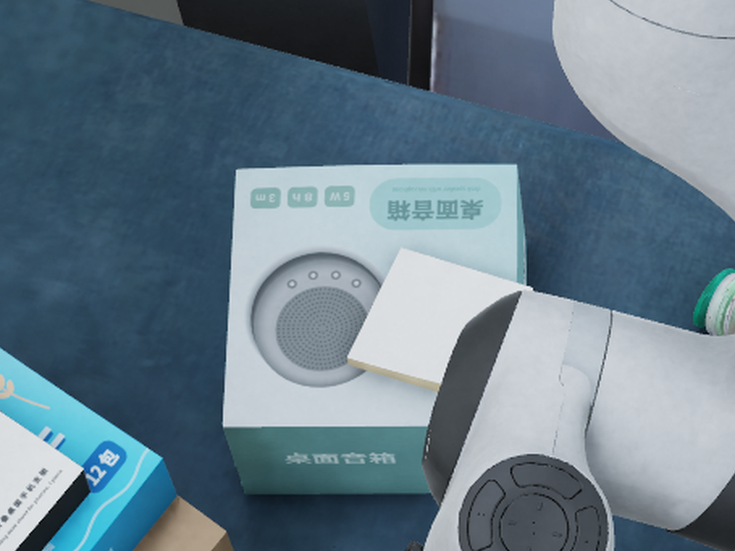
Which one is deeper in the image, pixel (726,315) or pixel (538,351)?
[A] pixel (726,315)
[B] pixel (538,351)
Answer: A
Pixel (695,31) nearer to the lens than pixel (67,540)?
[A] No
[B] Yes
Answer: B
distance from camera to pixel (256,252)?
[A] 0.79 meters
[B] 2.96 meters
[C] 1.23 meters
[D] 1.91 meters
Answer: D
